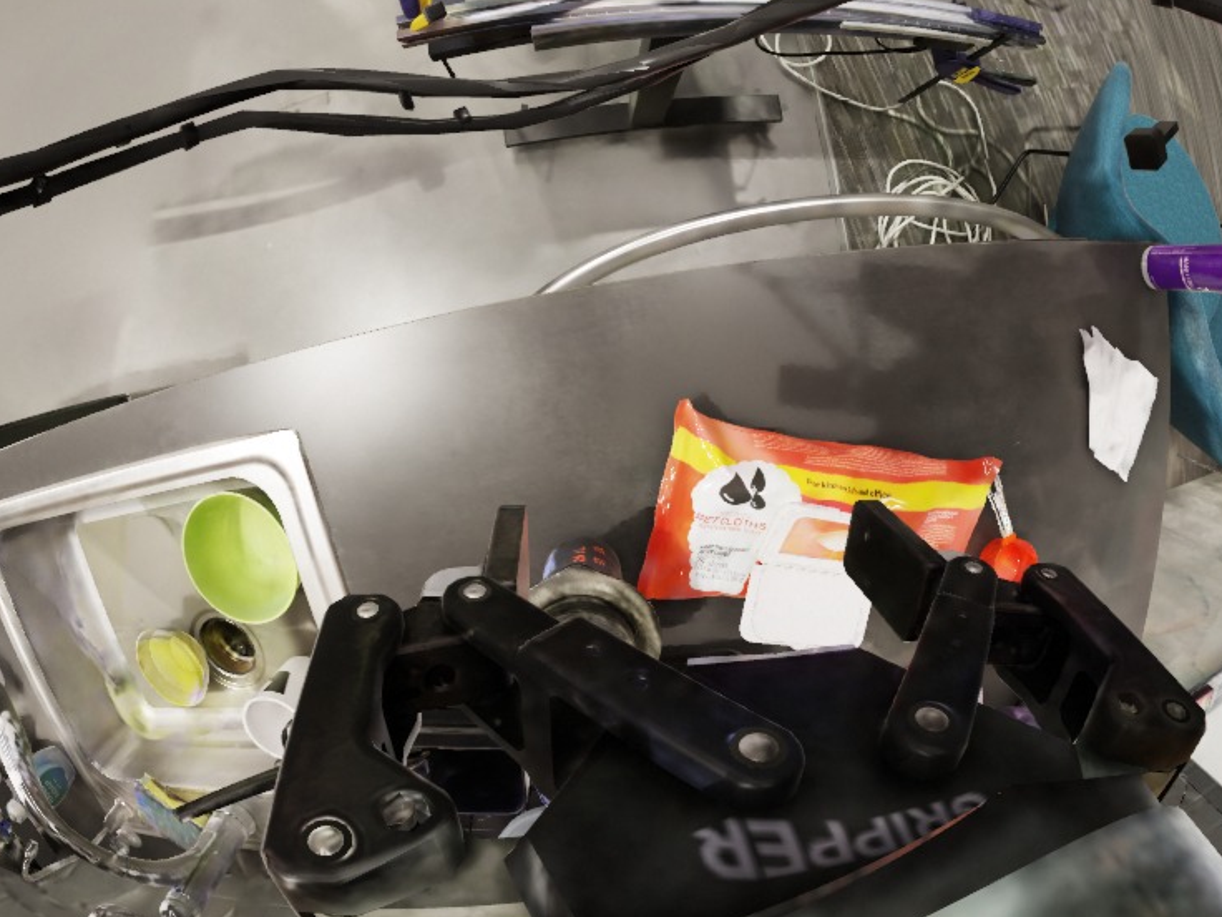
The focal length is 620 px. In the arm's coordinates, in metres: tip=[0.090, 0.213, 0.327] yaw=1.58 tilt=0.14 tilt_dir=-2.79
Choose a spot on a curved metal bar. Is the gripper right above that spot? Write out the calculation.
Curved metal bar: pixel (576, 274)
Going straight down, the gripper lands at: (623, 385)
Offset right in the image ≈ -0.037 m
Offset up in the image ≈ 0.088 m
Image right, in the arm's axes = (cos(yaw), sin(yaw)) = (cos(1.58), sin(1.58)) = (-0.009, 1.000)
Image up, in the arm's axes = (-sin(yaw), cos(yaw)) = (-1.000, -0.009)
Move = offset right × image right + offset up × image up = -0.037 × (-0.009, 1.000) + 0.088 × (-1.000, -0.009) = (-0.088, -0.038) m
New position = tip + move = (0.090, 0.213) + (-0.088, -0.038) = (0.002, 0.175) m
Length of the move = √((-0.088)² + (-0.038)²) = 0.096 m
Lined up (within 0.02 m)? 0.096 ≥ 0.02, so no
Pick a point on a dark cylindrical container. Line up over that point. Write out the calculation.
Dark cylindrical container: pixel (585, 577)
Going straight down, the gripper lands at: (623, 385)
Offset right in the image ≈ -0.028 m
Offset up in the image ≈ -0.106 m
Image right, in the arm's axes = (cos(yaw), sin(yaw)) = (cos(1.58), sin(1.58)) = (-0.009, 1.000)
Image up, in the arm's axes = (-sin(yaw), cos(yaw)) = (-1.000, -0.009)
Move = offset right × image right + offset up × image up = -0.028 × (-0.009, 1.000) + (-0.106) × (-1.000, -0.009) = (0.106, -0.027) m
New position = tip + move = (0.090, 0.213) + (0.106, -0.027) = (0.196, 0.186) m
Length of the move = √(0.106² + (-0.027)²) = 0.109 m
Lined up already (within 0.02 m)? 0.109 ≥ 0.02, so no
